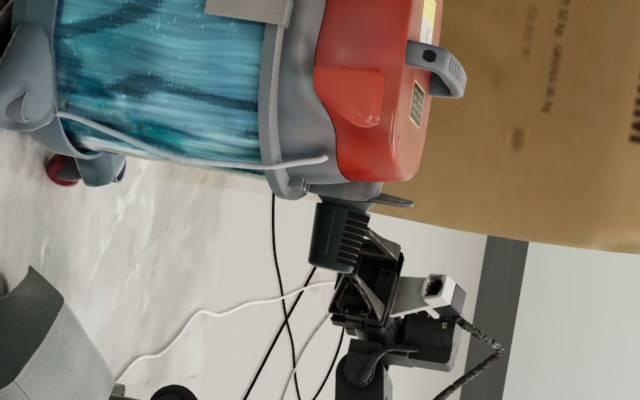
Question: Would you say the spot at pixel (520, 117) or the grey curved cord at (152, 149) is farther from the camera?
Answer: The spot at pixel (520, 117).

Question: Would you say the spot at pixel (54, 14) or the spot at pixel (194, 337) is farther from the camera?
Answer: The spot at pixel (194, 337).

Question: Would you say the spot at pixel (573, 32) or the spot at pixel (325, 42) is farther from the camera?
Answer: The spot at pixel (573, 32).

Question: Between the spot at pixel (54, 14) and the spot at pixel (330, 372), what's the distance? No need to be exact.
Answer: About 1.8 meters.

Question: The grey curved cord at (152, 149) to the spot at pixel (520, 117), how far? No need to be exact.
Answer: About 1.4 meters.

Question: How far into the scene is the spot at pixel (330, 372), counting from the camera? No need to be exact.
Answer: About 3.9 meters.

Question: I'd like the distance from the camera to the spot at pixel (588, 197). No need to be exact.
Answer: About 3.5 meters.

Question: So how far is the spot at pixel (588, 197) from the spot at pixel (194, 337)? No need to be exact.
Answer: About 0.7 meters.

